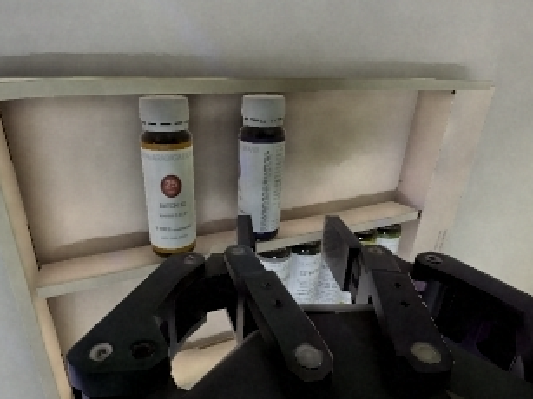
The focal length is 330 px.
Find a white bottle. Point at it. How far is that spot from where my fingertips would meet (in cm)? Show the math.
Where the fingertips would meet: at (286, 232), depth ≈ 17.2 cm
White bottle: at (165, 162), depth ≈ 14.8 cm
Forward = object depth - fingertip depth = 14.8 - 17.2 = -2.4 cm
Right of the fingertips ≈ -5.7 cm
Down from the fingertips ≈ -3.2 cm
Straight-line distance = √(forward² + right² + down²) = √((-2.4)² + (-5.7)² + (-3.2)²) = 7.0 cm
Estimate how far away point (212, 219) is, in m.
0.198
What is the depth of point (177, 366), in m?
0.217
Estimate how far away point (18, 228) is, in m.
0.140
